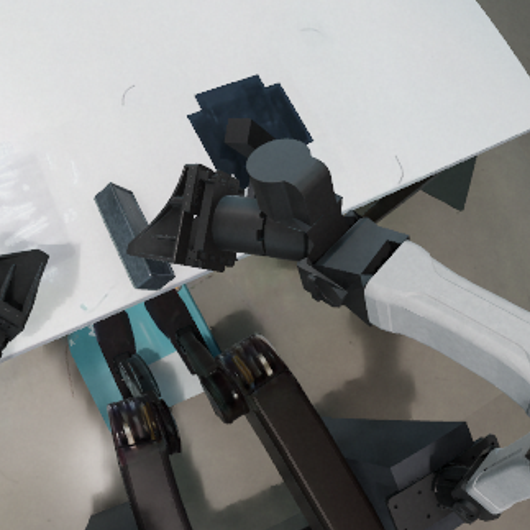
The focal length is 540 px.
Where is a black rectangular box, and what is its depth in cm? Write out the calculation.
Pixel: (122, 232)
Opposite edges: (105, 185), (158, 290)
Size in the image = √((158 - 105)² + (290 - 185)²) = 118 px
Actual size ≈ 13.5 cm
Distance from the camera = focal length · actual size / size in the image = 540 · 13.5 / 118 = 61.8 cm
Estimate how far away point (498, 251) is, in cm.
155.5
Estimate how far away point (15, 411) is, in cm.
129.4
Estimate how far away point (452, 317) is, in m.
0.37
